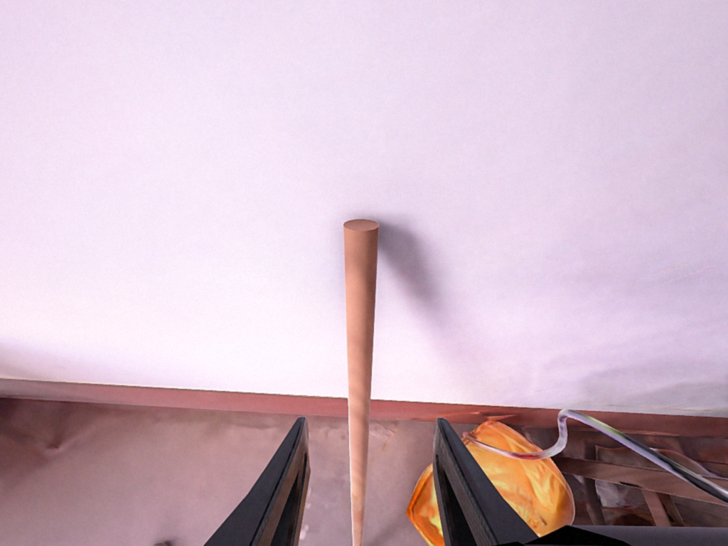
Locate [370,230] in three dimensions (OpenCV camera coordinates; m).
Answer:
(0.003, -0.020, 0.115)

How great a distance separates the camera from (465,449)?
0.282 ft

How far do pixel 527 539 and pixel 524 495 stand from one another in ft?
1.439

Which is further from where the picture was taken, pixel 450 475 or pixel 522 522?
pixel 450 475

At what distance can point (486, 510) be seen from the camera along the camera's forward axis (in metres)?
0.065

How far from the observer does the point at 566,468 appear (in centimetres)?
47.7

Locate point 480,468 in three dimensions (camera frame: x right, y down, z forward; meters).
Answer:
(0.037, 0.063, 0.078)

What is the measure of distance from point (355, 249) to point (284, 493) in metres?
0.092

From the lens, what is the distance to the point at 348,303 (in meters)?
0.138

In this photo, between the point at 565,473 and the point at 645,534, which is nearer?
the point at 645,534

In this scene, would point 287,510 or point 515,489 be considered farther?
point 515,489

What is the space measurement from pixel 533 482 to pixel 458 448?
428 mm

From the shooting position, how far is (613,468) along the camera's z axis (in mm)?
399

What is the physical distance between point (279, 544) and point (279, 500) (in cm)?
2.6

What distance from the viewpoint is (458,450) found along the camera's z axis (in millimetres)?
86

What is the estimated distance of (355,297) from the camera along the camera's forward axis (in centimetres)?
13.3

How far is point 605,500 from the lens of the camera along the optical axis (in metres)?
0.453
